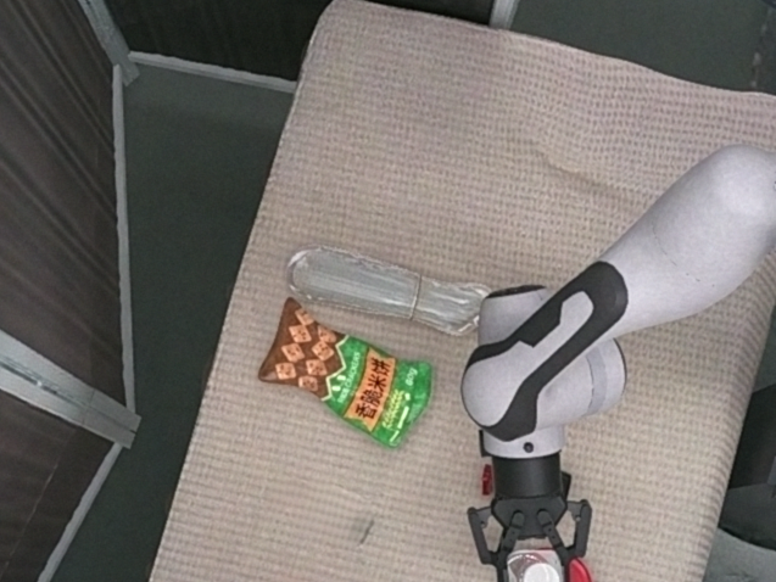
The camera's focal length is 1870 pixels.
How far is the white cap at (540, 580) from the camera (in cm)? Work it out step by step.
True span ≈ 3.8 cm
Endpoints: (522, 580), (558, 580)
Span in pixels = 558 − 522 = 36 px
Depth = focal length × true span ÷ span in pixels = 1870 × 3.8 ÷ 36 = 197.4 cm
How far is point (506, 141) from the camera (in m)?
2.305
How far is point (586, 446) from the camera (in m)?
2.224
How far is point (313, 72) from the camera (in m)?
2.332
